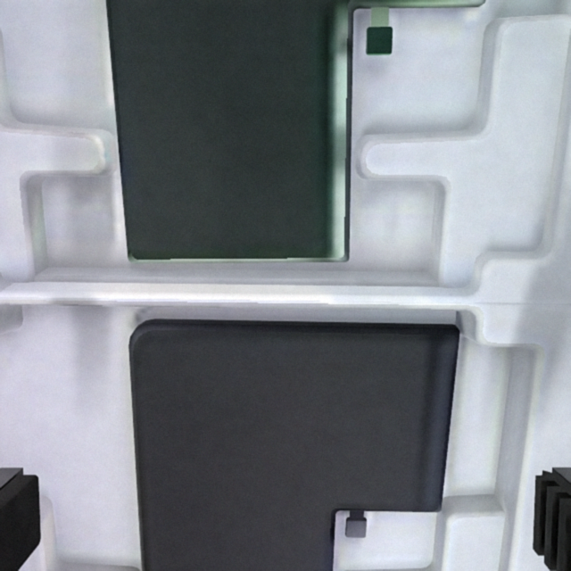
fingertips to the point at (489, 70) under 5.3 centimetres? Write 1 for yes and 0 for no. 0
Determine how far the end effector tips are from the point at (50, 399). Reply in plain English. Straight-line range from the fingertips to the point at (50, 399): 6 centimetres.
Compute the distance from the fingertips to the point at (109, 26). Reply in plain English. Straight-line range from the fingertips to the point at (109, 26): 9 centimetres.
